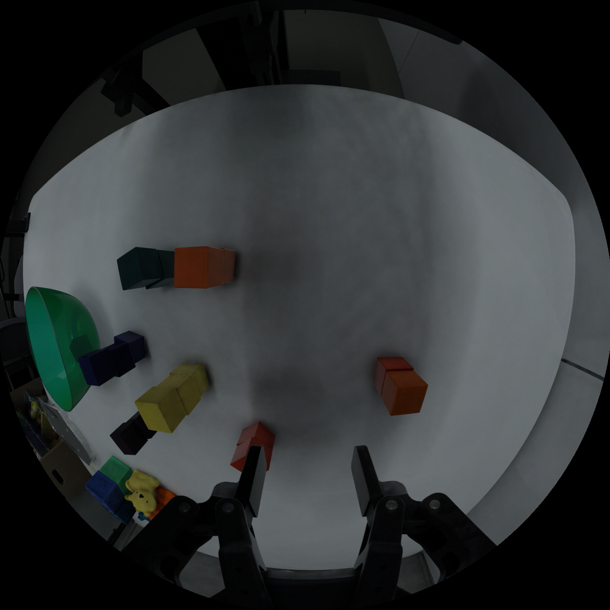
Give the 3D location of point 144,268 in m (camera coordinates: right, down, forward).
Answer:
(-0.115, -0.026, 0.120)

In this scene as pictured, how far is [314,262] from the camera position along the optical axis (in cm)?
16.6

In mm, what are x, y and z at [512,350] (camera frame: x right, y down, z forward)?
(269, 58, 177)

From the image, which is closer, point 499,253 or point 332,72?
point 499,253

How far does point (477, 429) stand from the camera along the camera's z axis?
0.197m

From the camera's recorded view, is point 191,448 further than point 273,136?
Yes

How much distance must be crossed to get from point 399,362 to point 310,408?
0.304 feet

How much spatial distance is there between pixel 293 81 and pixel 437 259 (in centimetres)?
104.4

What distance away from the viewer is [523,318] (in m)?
0.170

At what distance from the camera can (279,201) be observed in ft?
0.518

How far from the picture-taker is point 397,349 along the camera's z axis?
17.7 centimetres

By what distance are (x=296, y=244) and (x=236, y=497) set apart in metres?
0.167

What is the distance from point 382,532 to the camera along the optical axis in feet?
0.133

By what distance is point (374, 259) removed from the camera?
16.4cm

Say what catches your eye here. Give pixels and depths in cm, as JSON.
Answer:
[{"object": "yellow block", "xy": [201, 373], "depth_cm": 17.2}, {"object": "orange cube", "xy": [200, 273], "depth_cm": 11.6}, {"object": "green bowl", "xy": [69, 322], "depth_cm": 11.9}, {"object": "dark blue cube", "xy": [128, 363], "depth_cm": 14.6}, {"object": "yellow cube", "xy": [160, 403], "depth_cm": 10.8}]

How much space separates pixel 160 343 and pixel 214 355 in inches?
2.54

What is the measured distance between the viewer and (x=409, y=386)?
0.127m

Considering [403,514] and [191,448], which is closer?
[403,514]
